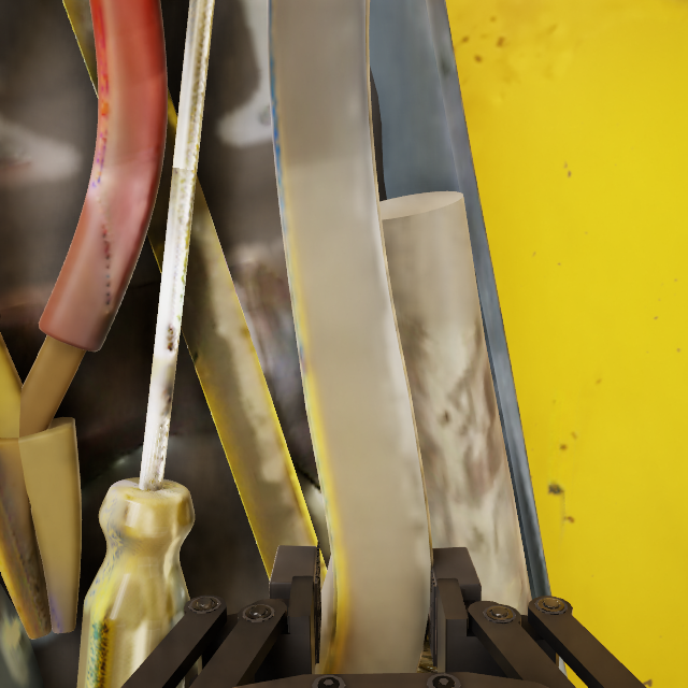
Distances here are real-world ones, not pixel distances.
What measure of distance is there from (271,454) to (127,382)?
0.148ft

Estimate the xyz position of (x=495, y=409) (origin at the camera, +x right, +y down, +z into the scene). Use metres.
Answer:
(0.041, 0.018, 0.224)

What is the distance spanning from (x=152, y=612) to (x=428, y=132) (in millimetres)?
145

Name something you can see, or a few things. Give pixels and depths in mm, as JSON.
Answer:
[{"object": "red handled pliers", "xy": [120, 234], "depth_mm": 196}, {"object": "screwdriver", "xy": [126, 606], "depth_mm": 206}]

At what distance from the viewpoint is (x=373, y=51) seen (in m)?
0.230

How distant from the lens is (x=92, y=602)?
0.690 ft

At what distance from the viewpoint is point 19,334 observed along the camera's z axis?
0.699 ft

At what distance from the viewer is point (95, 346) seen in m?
0.202

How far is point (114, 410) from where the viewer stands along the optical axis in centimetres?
22.6

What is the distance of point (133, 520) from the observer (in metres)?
0.204

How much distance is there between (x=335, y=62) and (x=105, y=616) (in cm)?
14.4

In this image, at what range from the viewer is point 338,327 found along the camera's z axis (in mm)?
157

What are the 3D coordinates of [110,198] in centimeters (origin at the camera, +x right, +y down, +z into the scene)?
(-5.5, -3.4, 19.4)

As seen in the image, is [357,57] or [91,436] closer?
[357,57]

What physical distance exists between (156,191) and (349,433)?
0.083 m

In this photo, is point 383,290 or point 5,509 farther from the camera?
point 5,509

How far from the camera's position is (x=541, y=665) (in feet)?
0.419

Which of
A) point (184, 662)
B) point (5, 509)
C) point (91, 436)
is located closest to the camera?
point (184, 662)
